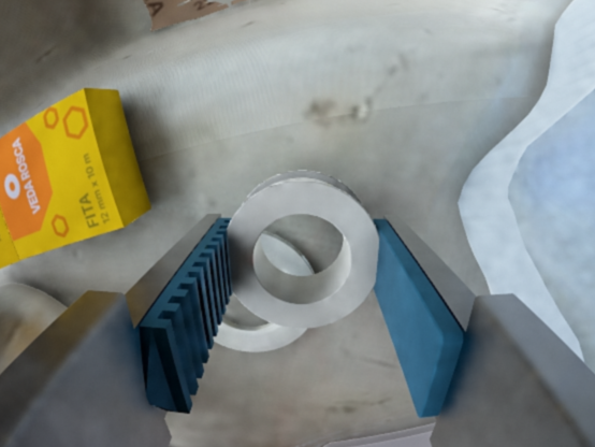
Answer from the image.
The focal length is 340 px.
Operator: How far are the gripper fingertips from the small yellow box near (82, 172)? Measure in cm. Reply in plain English.
Robot: My estimate: 6.9 cm.
